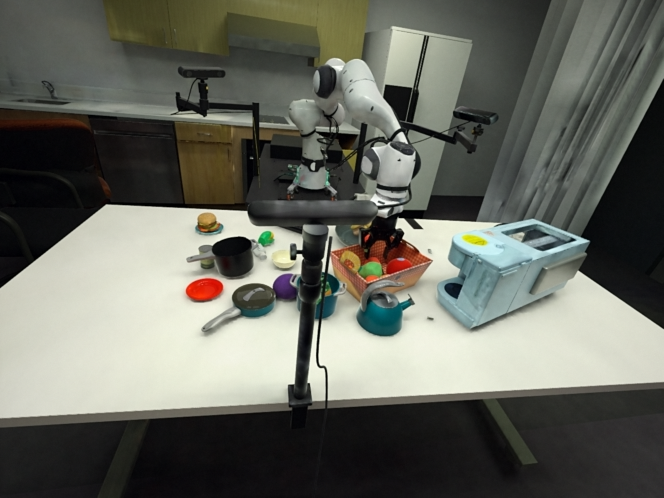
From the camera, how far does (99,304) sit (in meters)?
0.771

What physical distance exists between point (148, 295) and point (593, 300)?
1.371 meters

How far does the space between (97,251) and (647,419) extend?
99.42 inches

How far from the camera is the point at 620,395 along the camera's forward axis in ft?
5.456

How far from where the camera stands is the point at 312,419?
1.364 meters

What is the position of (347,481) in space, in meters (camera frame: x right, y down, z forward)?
(0.060, 0.876, 1.172)

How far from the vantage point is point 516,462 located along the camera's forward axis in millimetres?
1228

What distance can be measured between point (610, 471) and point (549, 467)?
0.882ft

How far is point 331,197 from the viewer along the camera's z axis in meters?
1.524

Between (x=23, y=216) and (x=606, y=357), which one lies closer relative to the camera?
(x=606, y=357)

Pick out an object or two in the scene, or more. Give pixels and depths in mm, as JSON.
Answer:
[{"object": "black saucepan", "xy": [233, 263], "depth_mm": 883}, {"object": "frying pan", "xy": [231, 314], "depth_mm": 756}, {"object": "light blue toaster oven", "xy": [490, 262], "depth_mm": 744}, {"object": "teal kettle", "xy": [377, 316], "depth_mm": 768}, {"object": "dark lid", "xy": [248, 300], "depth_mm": 790}]

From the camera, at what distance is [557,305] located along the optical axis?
987 millimetres

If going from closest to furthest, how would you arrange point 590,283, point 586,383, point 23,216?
point 586,383 → point 590,283 → point 23,216

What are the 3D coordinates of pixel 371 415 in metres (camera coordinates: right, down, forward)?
(0.178, 0.756, 1.409)

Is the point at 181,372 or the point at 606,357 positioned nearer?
the point at 181,372

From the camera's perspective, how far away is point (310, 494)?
112.2 cm

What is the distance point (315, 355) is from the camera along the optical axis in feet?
2.323

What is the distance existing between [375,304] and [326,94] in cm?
73.8
